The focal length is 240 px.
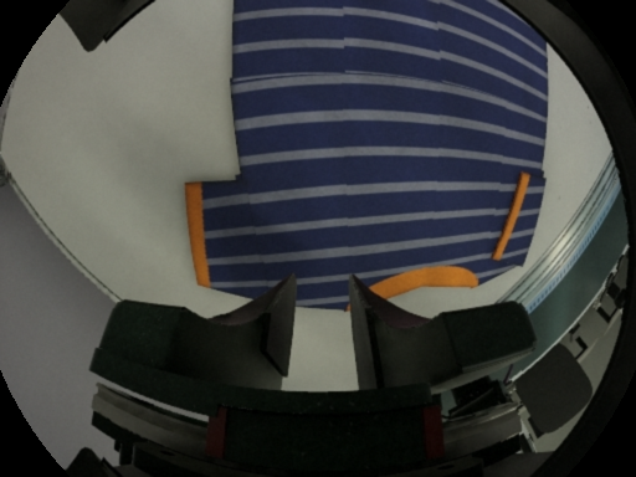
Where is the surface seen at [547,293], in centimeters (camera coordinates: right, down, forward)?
(41.2, 9.9, 27.5)

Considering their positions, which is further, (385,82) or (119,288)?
(119,288)

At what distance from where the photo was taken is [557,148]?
0.161 meters

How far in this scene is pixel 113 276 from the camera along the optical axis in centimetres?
19.6

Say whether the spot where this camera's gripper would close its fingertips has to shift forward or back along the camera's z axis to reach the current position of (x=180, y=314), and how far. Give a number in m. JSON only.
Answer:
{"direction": "back", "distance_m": 0.107}

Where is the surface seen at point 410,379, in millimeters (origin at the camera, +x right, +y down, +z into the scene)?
(21, 31, 44)

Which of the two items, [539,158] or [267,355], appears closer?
[267,355]

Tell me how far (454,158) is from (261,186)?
153mm

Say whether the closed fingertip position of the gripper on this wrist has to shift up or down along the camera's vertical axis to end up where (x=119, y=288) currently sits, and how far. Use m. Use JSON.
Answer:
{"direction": "down", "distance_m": 0.039}

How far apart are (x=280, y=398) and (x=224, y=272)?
0.618 ft

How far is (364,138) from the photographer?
0.154m

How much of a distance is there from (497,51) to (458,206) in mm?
153

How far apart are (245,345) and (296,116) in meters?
0.139

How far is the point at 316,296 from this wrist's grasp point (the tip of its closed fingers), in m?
0.081

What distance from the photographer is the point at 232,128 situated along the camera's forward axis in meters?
0.147

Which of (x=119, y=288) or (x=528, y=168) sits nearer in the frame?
(x=528, y=168)

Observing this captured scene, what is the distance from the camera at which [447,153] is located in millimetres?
161

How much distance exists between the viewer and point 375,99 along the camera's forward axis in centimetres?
14.1

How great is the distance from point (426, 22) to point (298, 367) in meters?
0.385

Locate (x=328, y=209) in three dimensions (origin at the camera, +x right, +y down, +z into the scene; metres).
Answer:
(0.008, -0.022, 0.177)

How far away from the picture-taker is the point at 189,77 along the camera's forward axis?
0.410 feet

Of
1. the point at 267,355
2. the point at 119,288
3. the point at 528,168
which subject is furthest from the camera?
the point at 119,288

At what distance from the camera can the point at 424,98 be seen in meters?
0.140

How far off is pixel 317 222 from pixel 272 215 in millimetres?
35

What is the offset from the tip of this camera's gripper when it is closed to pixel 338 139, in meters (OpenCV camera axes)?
(0.012, -0.088, 0.012)

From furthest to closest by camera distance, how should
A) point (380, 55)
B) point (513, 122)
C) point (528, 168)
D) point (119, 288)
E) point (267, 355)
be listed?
point (119, 288)
point (528, 168)
point (513, 122)
point (380, 55)
point (267, 355)

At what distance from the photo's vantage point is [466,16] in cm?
10.3
